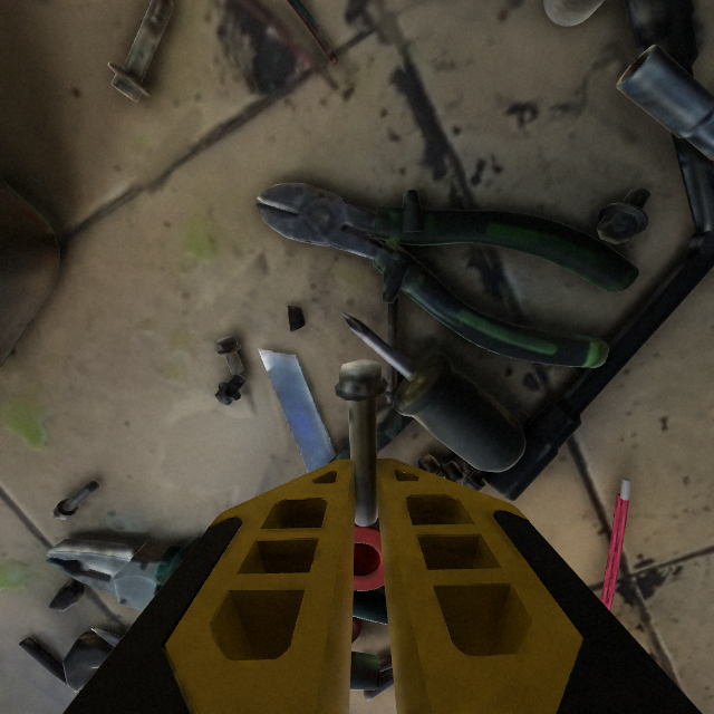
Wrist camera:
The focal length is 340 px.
Q: Compute the depth of the stubby screwdriver near <492, 437> in camera coordinates. (in inches)
A: 5.5 inches
Q: Tell me the distance between the spot at <542, 143> and the red wires near <616, 538>. (in inches)
A: 7.4 inches
Q: Please tell me whether the blue-grey cutter blade near <286, 366> or the spot at <96, 546> is farther from the camera.
A: The spot at <96, 546>
Q: At what distance from the camera does the spot at <105, 78> appear (inches)?
A: 5.5 inches
